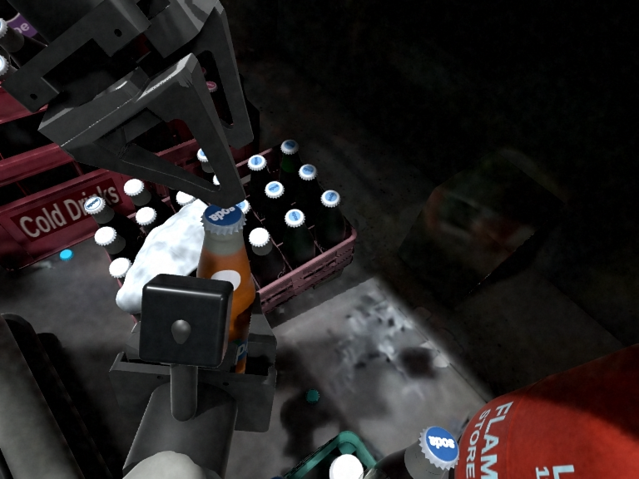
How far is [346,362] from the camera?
694mm

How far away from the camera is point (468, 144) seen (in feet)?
2.823

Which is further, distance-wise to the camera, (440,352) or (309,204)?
(440,352)

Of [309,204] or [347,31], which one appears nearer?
[309,204]

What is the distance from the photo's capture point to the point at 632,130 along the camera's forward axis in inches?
24.11

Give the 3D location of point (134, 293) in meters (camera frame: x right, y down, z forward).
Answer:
(-0.237, 0.069, 0.475)

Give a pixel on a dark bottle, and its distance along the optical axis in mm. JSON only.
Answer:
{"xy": [324, 222], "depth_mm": 601}

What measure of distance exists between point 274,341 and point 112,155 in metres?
0.156

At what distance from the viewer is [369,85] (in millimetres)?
1009

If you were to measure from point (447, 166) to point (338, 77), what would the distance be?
0.424m

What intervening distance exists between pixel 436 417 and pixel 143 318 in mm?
629

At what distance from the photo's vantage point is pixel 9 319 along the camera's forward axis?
21.76 inches

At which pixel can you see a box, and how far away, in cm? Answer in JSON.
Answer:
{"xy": [466, 229], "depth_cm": 65.3}

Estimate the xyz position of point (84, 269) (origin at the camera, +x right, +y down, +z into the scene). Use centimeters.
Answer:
(-45.8, 5.8, 72.3)

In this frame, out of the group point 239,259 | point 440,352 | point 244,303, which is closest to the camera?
point 239,259

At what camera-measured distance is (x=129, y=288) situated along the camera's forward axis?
47.8 centimetres

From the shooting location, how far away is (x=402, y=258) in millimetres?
839

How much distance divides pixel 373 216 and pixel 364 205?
3.8 centimetres

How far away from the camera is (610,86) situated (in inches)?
23.94
